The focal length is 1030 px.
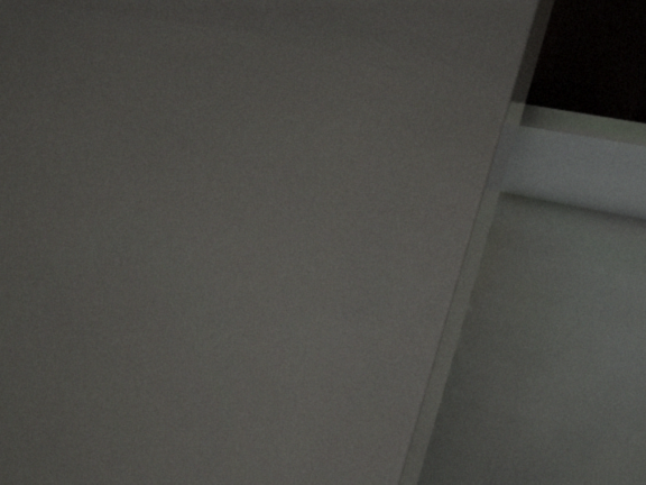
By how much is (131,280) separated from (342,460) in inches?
5.25

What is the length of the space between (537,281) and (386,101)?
16.9 cm

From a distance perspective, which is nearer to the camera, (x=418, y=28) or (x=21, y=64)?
(x=418, y=28)

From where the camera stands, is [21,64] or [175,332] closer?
[175,332]

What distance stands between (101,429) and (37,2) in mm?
244

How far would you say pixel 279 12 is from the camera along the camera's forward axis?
520mm

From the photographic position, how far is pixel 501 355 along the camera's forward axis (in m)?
0.580

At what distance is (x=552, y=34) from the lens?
584 mm

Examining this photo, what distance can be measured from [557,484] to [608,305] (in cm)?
10.5

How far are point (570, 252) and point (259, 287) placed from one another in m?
0.219

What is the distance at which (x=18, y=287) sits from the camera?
19.34 inches

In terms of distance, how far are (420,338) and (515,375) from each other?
0.521 feet

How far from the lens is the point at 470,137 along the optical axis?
466 mm

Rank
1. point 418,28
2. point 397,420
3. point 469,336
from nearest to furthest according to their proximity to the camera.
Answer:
point 397,420 < point 418,28 < point 469,336

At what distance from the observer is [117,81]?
52.7 centimetres

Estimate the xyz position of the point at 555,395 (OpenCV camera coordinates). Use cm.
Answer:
(12.9, 8.5, 56.4)

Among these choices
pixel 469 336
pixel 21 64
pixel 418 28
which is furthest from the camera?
pixel 469 336

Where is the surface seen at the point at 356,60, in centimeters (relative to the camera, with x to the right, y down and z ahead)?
(1.6, -8.8, 49.8)

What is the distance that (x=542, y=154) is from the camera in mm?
559

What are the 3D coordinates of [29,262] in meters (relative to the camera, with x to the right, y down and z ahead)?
(-0.140, 0.009, 0.496)

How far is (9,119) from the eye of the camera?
1.750 ft

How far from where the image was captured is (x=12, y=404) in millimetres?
467

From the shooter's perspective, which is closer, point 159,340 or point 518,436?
point 159,340
